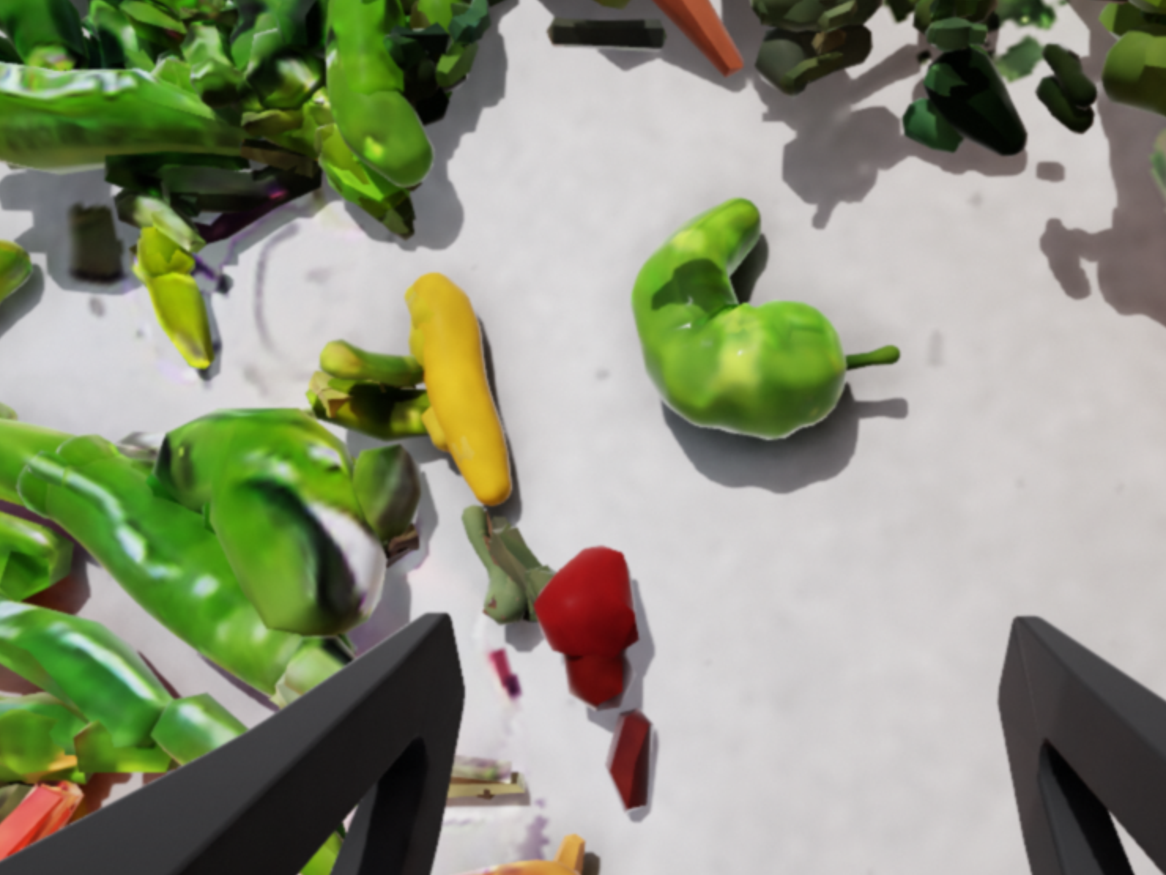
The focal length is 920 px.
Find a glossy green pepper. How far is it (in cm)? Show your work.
Position in the image: (714, 382)
Edges: (655, 249), (823, 417)
Apparent size = √((823 - 655)² + (417 - 249)²) = 238 px
Physical size ≈ 5.8 cm
Distance = focal length · physical size / apparent size = 920 · 5.8 / 238 = 22.4 cm
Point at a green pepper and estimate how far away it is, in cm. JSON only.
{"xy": [14, 454], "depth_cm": 24.4}
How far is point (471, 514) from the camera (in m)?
0.237
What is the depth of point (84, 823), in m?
0.065
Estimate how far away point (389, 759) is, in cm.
9.2
